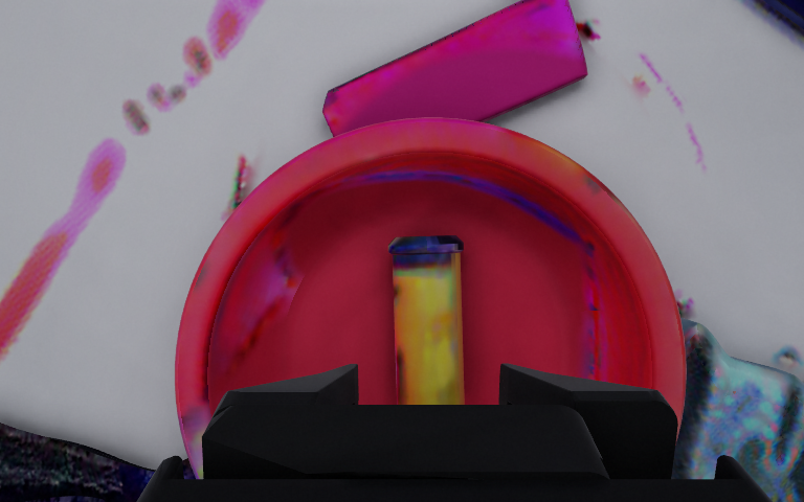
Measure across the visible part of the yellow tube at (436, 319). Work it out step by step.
Physical size: about 2.6 cm
Edge pixels: (394, 320), (461, 319)
Size in pixels = sqrt((461 - 394)^2 + (320 - 319)^2) = 67 px
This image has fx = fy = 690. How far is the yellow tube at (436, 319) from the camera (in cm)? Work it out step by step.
Distance from the camera = focal length * physical size / size in pixels = 690 * 2.6 / 67 = 26.8 cm
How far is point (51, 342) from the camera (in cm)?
30.4
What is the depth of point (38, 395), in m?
0.304
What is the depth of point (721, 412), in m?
0.263
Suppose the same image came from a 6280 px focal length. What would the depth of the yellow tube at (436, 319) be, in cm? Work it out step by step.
Distance from the camera = focal length * physical size / size in pixels = 6280 * 2.6 / 67 = 243.7 cm
